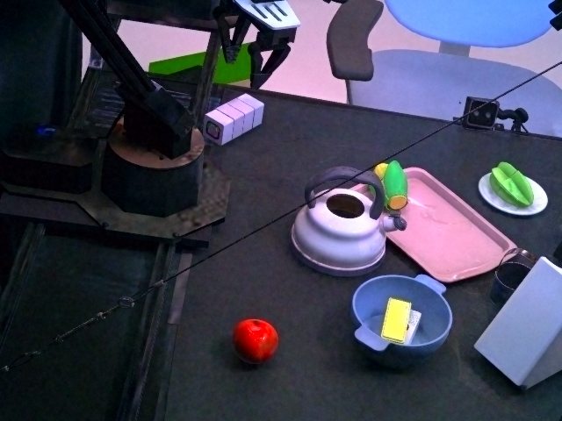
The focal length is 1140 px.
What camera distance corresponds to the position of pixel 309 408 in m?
1.273

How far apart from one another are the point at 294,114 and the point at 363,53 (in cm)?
39.1

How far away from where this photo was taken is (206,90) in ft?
5.654

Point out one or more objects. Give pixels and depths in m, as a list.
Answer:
- tomato (261, 338): 1.289 m
- green vegetable (507, 182): 1.609 m
- blue pot (399, 286): 1.397 m
- white segmented block (227, 110): 1.654 m
- kettle (352, 224): 1.437 m

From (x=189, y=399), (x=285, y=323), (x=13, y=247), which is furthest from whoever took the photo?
(x=13, y=247)

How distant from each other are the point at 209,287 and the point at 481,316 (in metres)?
0.344

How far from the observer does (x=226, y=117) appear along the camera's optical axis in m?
1.641

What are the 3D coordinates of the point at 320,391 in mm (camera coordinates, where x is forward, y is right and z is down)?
(1295, 45, 206)

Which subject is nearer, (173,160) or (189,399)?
(189,399)

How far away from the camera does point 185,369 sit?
4.246 ft

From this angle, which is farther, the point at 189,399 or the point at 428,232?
the point at 428,232

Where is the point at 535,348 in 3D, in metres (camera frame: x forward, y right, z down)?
(1.307, 0.291, 0.158)

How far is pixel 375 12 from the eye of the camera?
86.97 inches

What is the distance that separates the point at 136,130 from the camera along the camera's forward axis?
144.8cm

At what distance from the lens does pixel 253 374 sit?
1302mm

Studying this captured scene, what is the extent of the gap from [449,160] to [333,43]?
19.09 inches

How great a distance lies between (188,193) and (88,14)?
324 millimetres

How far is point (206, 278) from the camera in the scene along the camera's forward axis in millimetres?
1420
